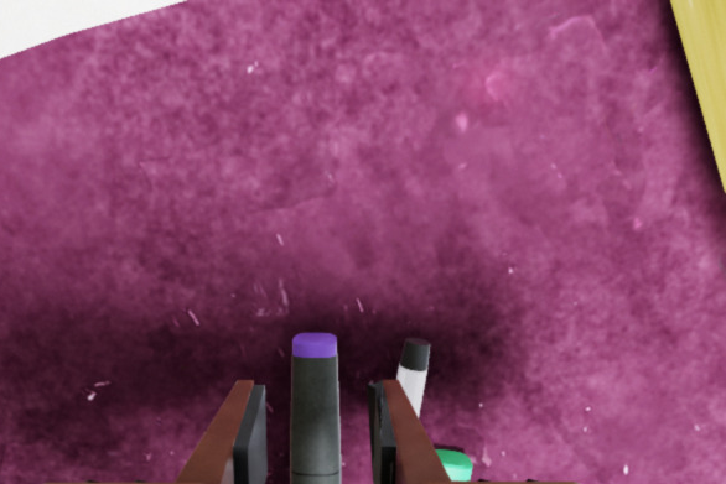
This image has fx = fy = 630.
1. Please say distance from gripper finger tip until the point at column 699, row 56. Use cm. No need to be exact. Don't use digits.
Fourteen centimetres
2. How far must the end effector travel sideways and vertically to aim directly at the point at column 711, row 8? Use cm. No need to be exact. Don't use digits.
Ten centimetres right, ten centimetres up
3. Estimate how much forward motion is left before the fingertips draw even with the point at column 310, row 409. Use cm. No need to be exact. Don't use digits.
Two centimetres
